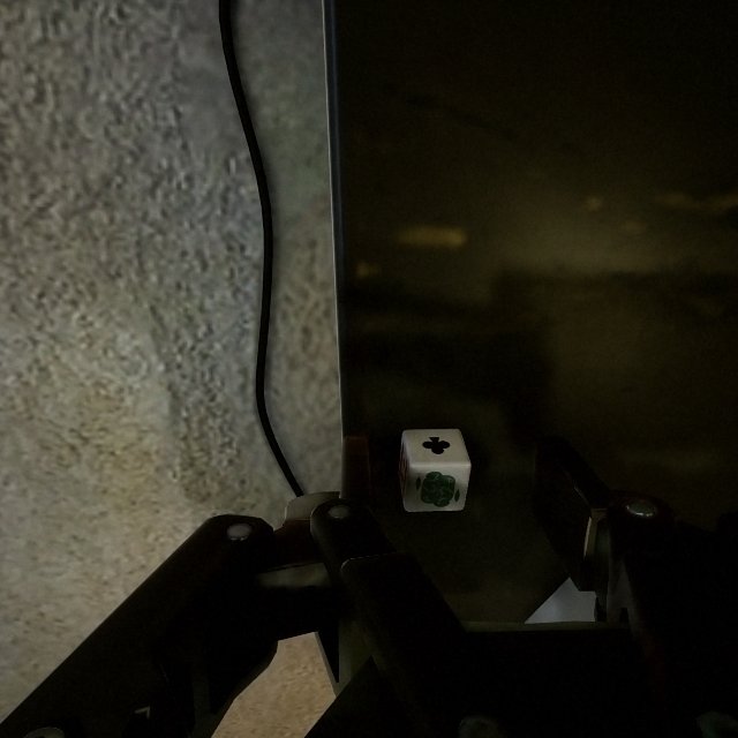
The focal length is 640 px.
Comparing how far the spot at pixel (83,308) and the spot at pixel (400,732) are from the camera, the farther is the spot at pixel (83,308).
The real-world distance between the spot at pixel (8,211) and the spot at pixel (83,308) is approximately 9.8 cm.
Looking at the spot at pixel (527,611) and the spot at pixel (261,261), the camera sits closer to the spot at pixel (527,611).
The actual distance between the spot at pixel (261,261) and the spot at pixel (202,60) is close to 16.4 cm.
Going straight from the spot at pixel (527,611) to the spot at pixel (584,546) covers 9.2 cm.
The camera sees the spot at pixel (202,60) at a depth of 48.6 cm.
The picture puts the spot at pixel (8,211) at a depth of 53.1 cm.
